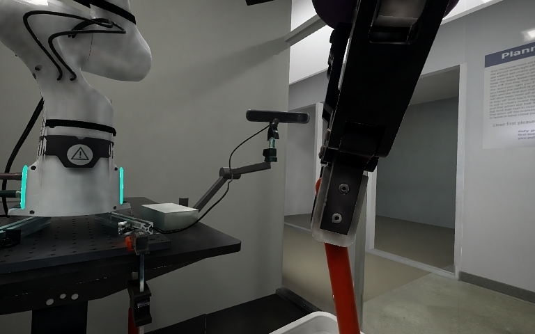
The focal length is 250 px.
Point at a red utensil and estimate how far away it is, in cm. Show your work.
Location: (342, 289)
Edge pixels: (332, 289), (353, 286)
Size in the image = √((353 - 332)² + (289 - 286)²) = 21 px
Real size ≈ 1.1 cm
Depth = focal length × real size / size in the image = 250 × 1.1 / 21 = 13.1 cm
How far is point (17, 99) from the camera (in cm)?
123.0
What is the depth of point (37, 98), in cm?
127.2
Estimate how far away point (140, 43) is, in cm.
53.3
